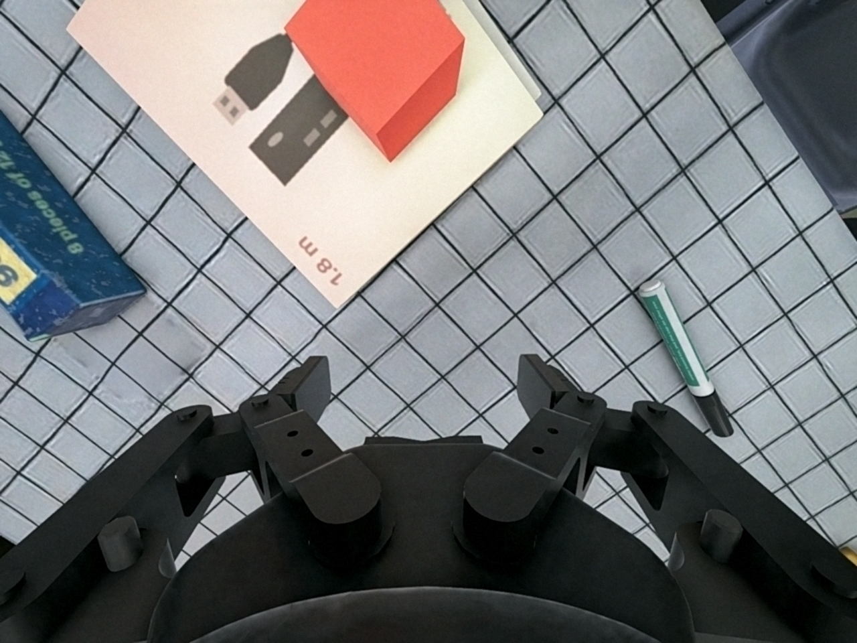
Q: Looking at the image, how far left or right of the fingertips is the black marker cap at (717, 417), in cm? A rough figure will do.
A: 23 cm to the right.
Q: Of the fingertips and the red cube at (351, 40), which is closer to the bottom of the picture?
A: The fingertips.
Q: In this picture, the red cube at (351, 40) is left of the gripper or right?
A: Left.
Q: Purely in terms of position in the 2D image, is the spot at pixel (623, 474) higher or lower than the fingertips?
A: Lower.
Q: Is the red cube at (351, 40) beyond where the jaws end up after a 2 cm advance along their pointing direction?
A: No.
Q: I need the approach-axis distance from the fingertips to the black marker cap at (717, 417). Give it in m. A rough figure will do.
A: 0.08 m.
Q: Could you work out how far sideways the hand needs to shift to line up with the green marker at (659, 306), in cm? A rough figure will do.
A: 17 cm to the right.
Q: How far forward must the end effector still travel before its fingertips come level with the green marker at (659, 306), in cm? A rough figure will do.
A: 9 cm.
